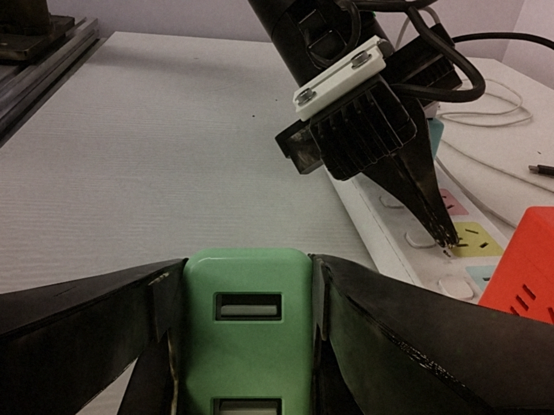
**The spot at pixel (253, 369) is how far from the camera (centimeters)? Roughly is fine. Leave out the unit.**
8

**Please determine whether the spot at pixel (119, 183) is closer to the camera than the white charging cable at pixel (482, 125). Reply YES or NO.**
YES

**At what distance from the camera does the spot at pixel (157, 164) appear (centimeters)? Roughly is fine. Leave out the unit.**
36

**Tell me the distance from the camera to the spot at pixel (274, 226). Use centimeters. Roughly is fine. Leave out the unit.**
30

